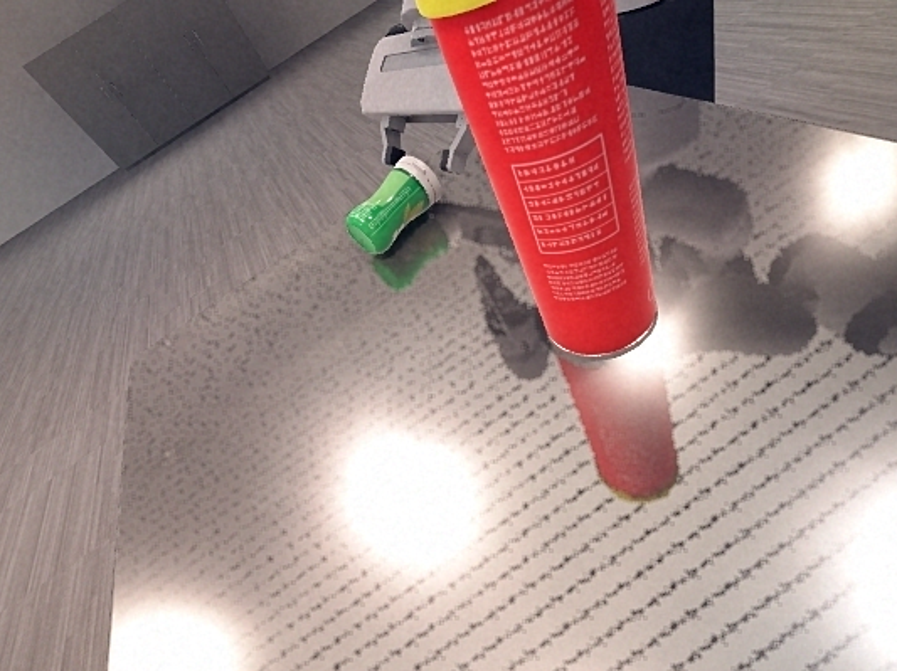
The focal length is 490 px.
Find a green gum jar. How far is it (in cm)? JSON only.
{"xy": [377, 216], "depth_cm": 43.7}
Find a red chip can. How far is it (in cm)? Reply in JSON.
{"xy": [554, 86], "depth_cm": 17.8}
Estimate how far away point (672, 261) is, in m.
0.32
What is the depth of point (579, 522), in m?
0.24
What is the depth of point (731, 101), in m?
1.71
